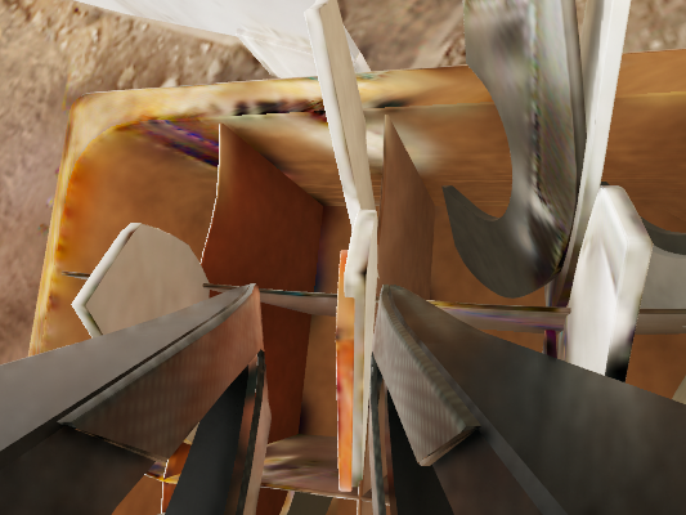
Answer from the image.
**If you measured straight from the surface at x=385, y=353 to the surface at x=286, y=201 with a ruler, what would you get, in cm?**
17.9 centimetres.

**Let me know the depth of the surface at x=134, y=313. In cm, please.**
13.6 centimetres.

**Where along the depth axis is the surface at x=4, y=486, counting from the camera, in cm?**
2.8 centimetres.

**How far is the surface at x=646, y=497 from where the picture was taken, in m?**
0.024 metres.

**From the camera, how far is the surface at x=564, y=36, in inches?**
4.4 inches.

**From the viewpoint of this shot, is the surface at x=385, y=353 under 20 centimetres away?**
Yes.

